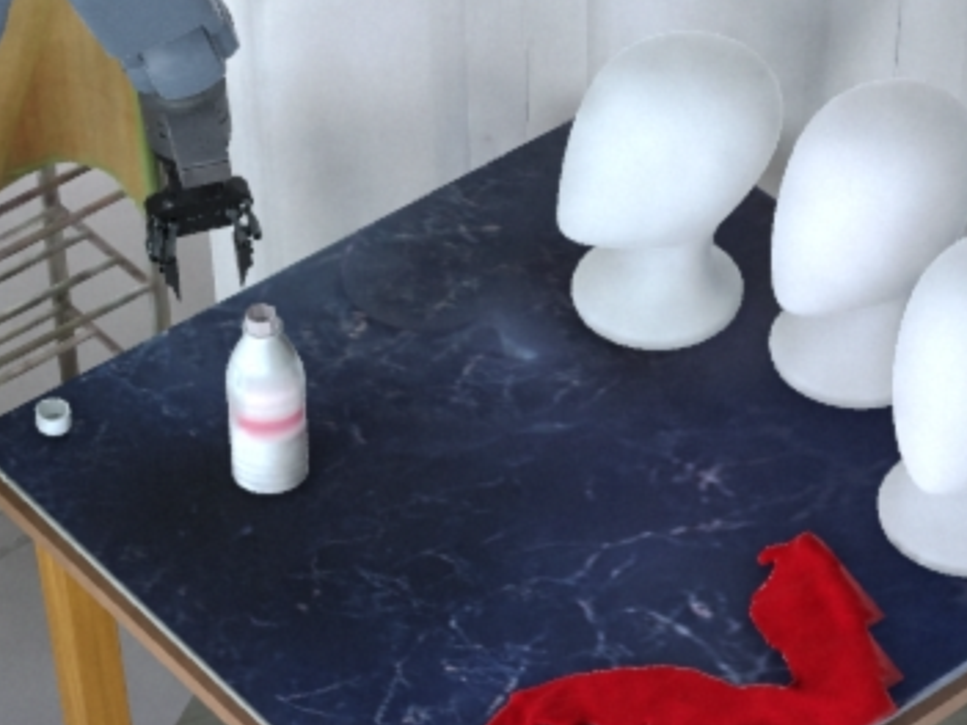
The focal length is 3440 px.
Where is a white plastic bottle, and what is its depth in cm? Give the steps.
Location: (274, 406)
Edges: (228, 399), (305, 396)
Apparent span = sqrt((305 - 228)**2 + (399 - 396)**2) = 77 px
True span ~ 6.7 cm
Distance from the camera = focal length * true span / apparent span = 3440 * 6.7 / 77 = 299.3 cm
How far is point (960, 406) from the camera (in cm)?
285.7
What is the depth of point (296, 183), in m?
3.785
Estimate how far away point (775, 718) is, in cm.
285.5
